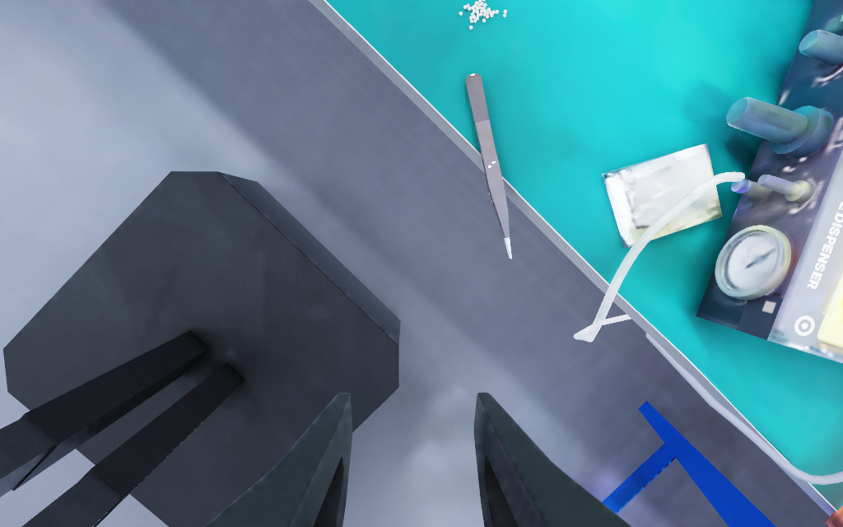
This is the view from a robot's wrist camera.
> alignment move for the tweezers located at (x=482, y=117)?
46 mm to the right, then 51 mm up.
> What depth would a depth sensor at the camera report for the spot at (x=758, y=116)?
227 mm.
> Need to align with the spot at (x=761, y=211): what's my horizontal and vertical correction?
215 mm to the right, then 0 mm up.
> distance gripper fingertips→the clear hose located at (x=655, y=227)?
217 mm.
